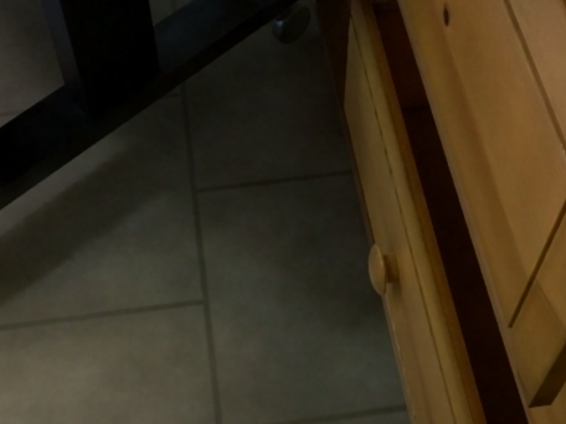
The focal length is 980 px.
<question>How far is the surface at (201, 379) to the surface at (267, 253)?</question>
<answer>Somewhere around 17.2 centimeters.</answer>
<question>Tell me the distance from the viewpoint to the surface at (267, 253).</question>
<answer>Somewhere near 115.2 centimeters.</answer>
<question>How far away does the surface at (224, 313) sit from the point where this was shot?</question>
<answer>111.0 centimeters from the camera.</answer>
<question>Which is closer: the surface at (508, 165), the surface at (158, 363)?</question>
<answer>The surface at (508, 165) is closest.</answer>
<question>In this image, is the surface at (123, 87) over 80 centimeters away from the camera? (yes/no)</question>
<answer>Yes.</answer>
